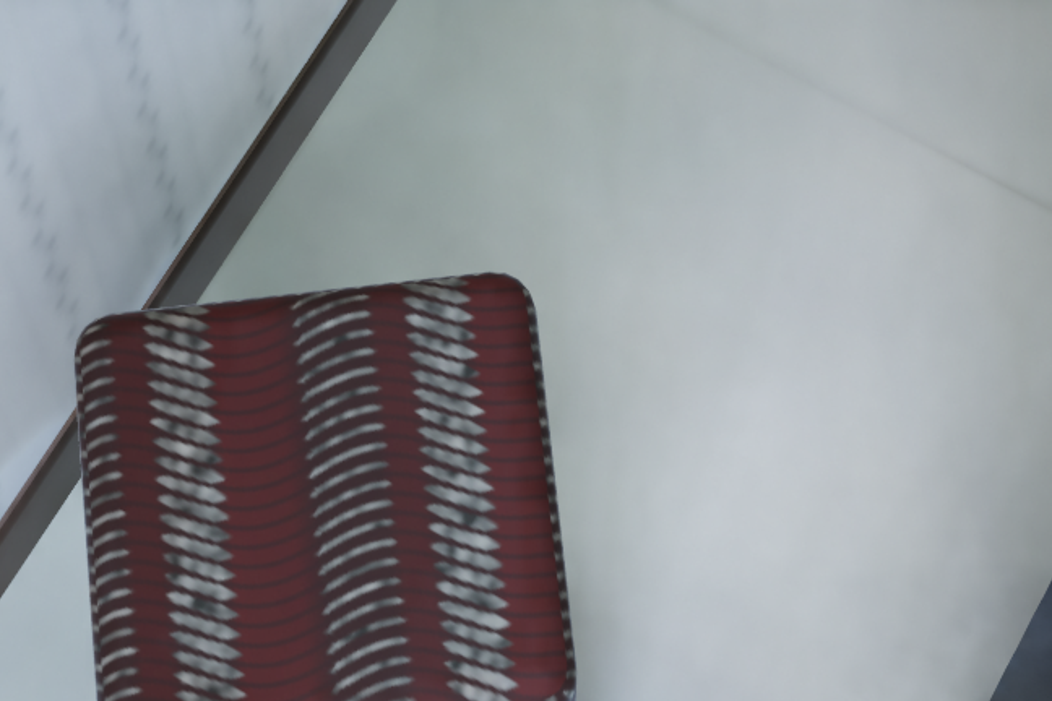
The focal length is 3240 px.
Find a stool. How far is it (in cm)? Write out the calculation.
Position in the image: (273, 593)
Edges: (90, 620), (564, 567)
Apparent span = √((564 − 90)² + (620 − 567)²) = 477 px
True span ≈ 27.3 cm
Distance = focal length × true span / apparent span = 3240 × 27.3 / 477 = 185.4 cm
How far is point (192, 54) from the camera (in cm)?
215.5
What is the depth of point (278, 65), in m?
2.333
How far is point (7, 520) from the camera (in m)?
2.282
